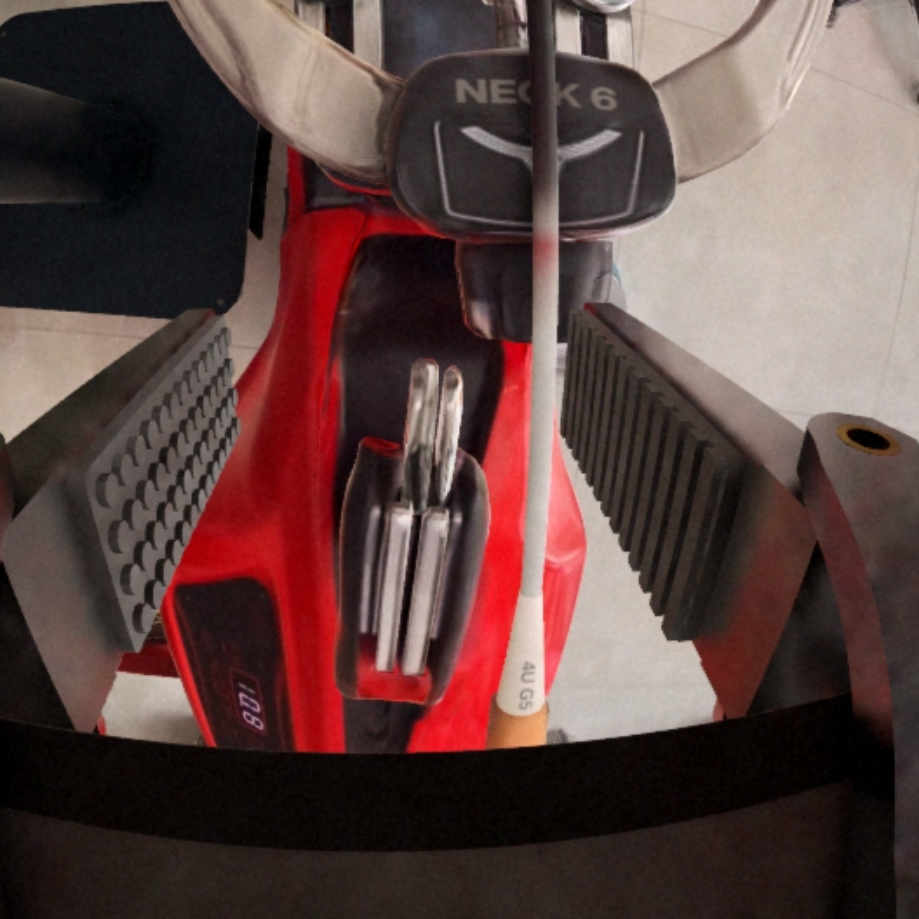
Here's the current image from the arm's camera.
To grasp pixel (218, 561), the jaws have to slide left.
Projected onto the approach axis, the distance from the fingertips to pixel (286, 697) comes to 227 mm.
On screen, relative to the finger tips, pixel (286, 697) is lower.
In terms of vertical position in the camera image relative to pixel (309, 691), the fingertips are further up.
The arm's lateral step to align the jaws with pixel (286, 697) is 80 mm left.
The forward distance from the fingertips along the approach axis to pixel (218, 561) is 269 mm.
